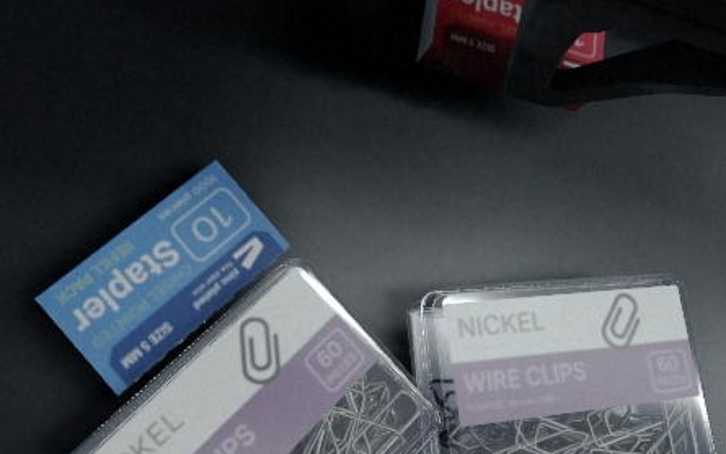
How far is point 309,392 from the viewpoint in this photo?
0.15 metres

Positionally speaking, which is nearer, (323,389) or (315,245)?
(323,389)

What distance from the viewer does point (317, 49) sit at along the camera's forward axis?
20.0cm

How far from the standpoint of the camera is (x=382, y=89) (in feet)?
0.67

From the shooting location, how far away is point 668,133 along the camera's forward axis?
229 millimetres

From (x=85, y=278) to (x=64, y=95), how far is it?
0.164 feet

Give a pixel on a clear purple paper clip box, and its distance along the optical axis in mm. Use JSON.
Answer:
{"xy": [594, 381], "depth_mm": 174}

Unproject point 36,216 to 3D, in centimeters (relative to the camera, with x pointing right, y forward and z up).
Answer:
(-7.7, 16.9, 0.2)

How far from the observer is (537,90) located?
185mm

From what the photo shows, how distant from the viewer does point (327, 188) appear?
0.630 ft

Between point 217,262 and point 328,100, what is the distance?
0.190 feet

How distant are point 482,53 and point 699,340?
103 mm

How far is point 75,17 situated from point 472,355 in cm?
12.8

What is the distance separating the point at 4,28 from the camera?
176 millimetres

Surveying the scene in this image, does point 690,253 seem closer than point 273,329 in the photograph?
No

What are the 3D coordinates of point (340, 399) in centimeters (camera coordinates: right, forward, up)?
(-0.5, 15.5, -3.6)

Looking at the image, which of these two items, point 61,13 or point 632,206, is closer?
point 61,13

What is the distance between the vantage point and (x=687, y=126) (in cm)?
23.2
